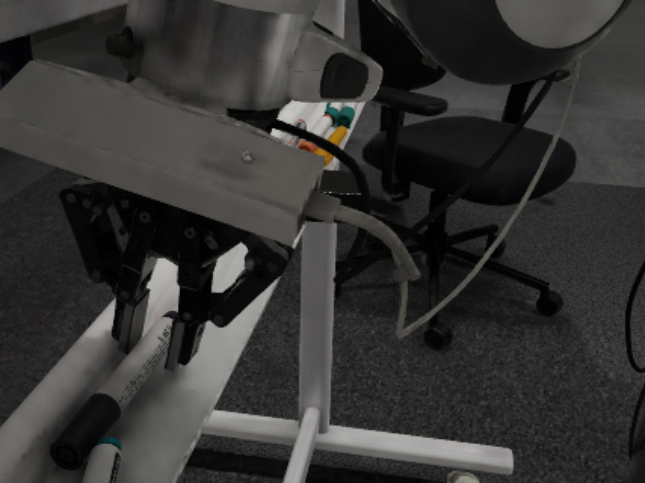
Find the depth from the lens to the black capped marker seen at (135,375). 0.44 m
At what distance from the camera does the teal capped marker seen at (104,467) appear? 0.37 m
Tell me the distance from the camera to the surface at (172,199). 0.31 m
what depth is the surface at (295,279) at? 2.29 m
